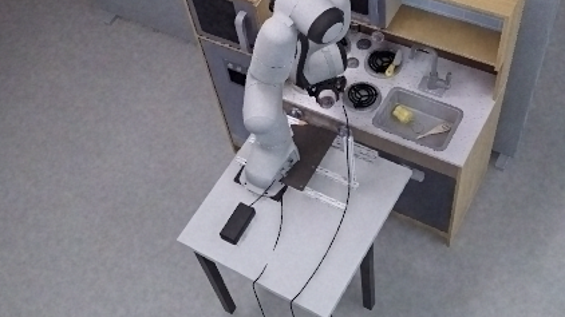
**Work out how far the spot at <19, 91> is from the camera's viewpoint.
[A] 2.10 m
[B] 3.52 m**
B

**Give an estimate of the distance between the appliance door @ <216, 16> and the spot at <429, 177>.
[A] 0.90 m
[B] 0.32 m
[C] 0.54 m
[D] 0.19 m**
A

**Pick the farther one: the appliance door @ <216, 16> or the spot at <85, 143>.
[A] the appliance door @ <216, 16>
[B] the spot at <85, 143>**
B

